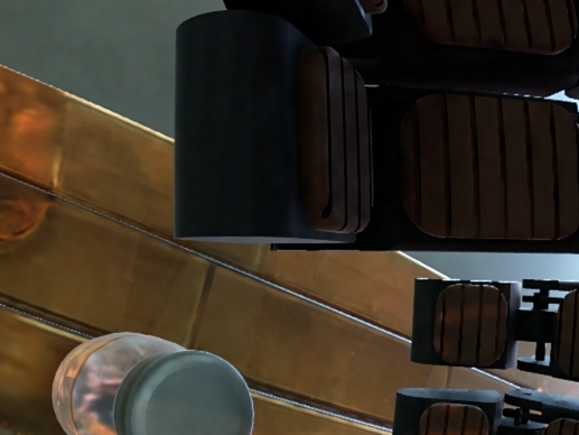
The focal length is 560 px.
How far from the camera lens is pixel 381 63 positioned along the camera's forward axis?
0.07 m

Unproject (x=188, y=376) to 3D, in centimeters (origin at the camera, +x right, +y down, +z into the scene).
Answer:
(-2.3, 3.7, 12.6)

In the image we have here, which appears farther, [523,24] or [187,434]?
[187,434]

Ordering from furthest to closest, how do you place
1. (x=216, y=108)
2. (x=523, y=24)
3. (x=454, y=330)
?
(x=454, y=330) → (x=523, y=24) → (x=216, y=108)

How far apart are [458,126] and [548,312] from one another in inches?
2.79

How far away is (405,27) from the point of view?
0.222ft

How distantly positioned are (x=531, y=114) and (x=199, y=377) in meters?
0.09

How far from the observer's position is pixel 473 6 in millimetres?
68

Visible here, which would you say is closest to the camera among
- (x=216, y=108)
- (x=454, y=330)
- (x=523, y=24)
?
(x=216, y=108)

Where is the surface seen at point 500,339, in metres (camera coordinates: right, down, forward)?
(0.047, 0.025, 0.116)

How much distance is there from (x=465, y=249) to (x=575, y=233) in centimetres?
1.6

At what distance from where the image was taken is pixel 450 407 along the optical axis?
113mm

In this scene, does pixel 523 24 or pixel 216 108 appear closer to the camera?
pixel 216 108

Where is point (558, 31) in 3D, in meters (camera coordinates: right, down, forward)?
(0.037, -0.025, 0.068)

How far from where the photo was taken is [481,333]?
117mm

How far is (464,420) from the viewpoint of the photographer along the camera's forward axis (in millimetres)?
113

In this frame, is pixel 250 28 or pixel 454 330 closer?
pixel 250 28

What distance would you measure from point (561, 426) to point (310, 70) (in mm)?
94

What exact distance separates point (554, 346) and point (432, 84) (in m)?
0.06

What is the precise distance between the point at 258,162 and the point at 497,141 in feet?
0.12

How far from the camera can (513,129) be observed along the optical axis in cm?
6.7

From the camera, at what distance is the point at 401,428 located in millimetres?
118

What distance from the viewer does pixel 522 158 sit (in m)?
0.07
